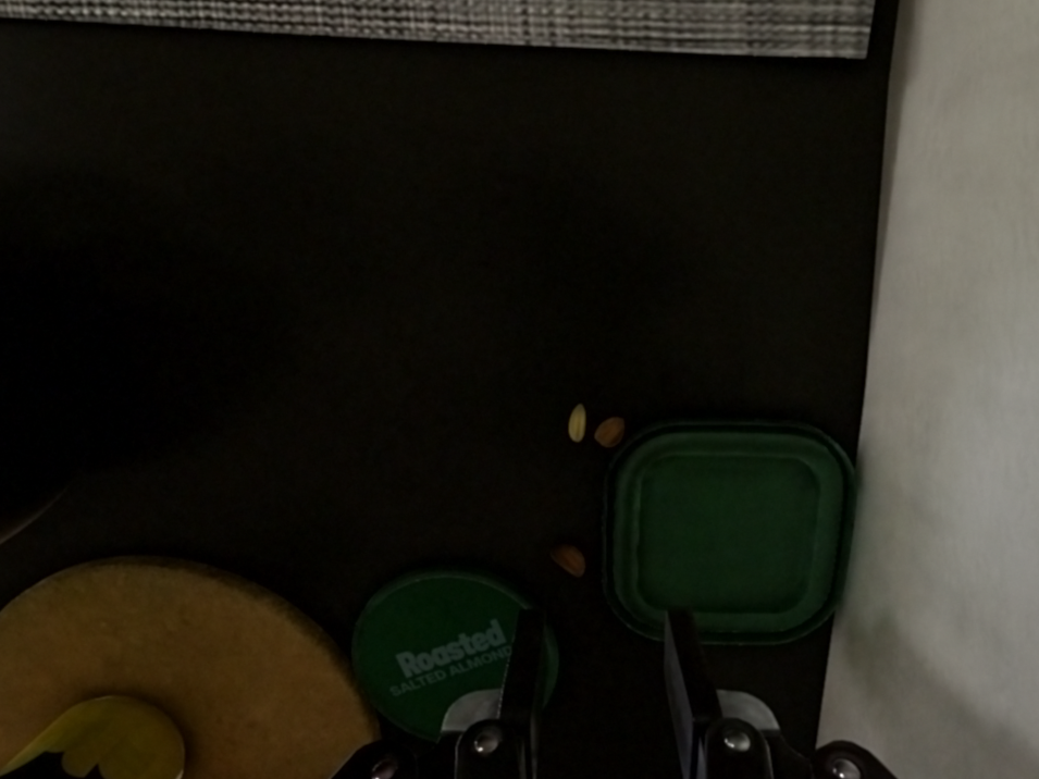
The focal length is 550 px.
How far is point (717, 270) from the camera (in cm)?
19.6
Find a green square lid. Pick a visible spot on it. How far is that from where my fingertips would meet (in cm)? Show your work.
Where the fingertips would meet: pixel (604, 638), depth ≈ 15.4 cm
Green square lid: pixel (763, 534), depth ≈ 21.8 cm
Ahead = object depth - fingertip depth = 21.8 - 15.4 = 6.4 cm
Right of the fingertips ≈ 6.5 cm
Down from the fingertips ≈ -1.0 cm
Distance = √(ahead² + right² + down²) = √(6.4² + 6.5² + (-1.0)²) = 9.2 cm
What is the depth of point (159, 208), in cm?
19.6
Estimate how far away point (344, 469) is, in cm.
21.9
